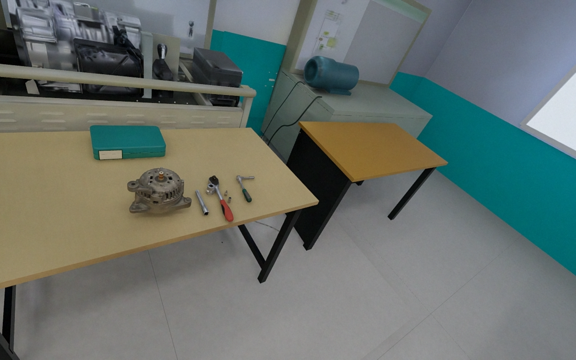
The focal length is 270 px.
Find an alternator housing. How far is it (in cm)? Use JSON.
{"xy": [144, 191], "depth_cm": 77.9}
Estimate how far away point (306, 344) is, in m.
1.46
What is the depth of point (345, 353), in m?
1.49
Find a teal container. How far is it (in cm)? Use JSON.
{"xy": [105, 146], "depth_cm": 97.9}
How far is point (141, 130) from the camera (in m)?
1.12
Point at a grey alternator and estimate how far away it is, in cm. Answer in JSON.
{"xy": [147, 205], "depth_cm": 83.1}
